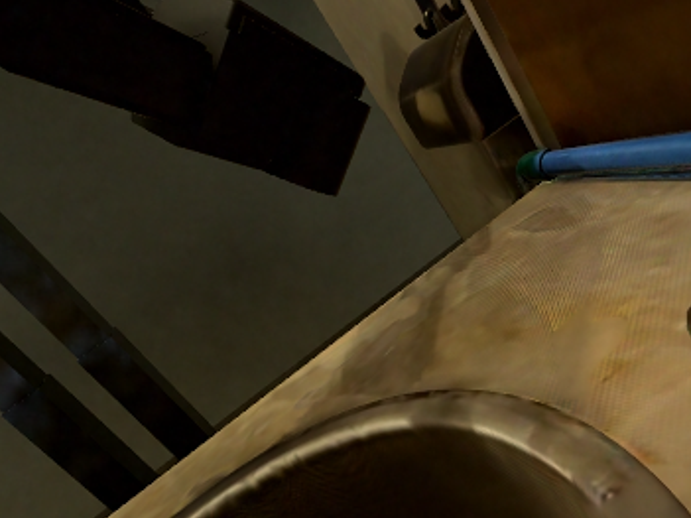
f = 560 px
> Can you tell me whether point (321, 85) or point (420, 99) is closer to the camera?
The nearer one is point (321, 85).
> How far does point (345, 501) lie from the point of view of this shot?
About 35 cm.
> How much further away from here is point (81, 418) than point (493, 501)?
Estimated 47 cm.
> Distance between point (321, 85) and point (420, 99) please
Roughly 17 cm.
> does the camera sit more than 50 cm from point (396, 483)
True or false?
False
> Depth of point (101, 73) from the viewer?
Point (101, 73) sits about 35 cm away.
